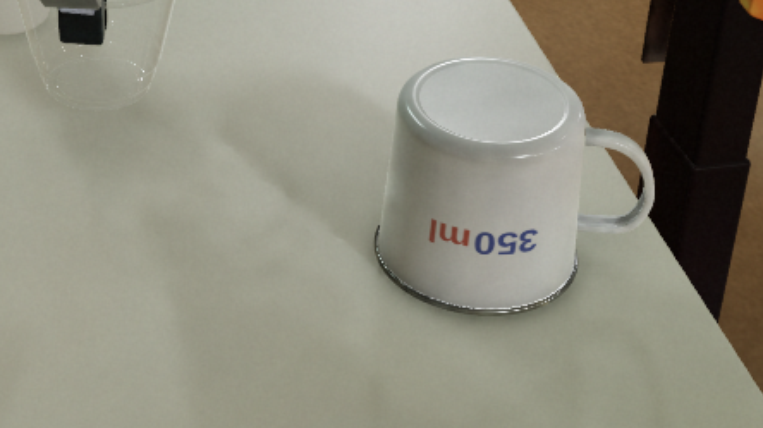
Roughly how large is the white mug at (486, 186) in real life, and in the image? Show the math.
Real size ≈ 12.5 cm
Endpoints: (388, 170), (647, 213)
Size in the image = sqrt((647 - 388)^2 + (213 - 170)^2) = 263 px
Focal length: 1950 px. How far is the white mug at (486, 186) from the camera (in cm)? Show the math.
Distance = focal length * real size / size in the image = 1950 * 12.5 / 263 = 92.7 cm
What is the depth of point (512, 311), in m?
0.909
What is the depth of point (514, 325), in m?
0.905
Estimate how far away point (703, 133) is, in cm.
147.3
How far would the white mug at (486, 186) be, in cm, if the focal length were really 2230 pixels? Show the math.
Distance = focal length * real size / size in the image = 2230 * 12.5 / 263 = 106.0 cm
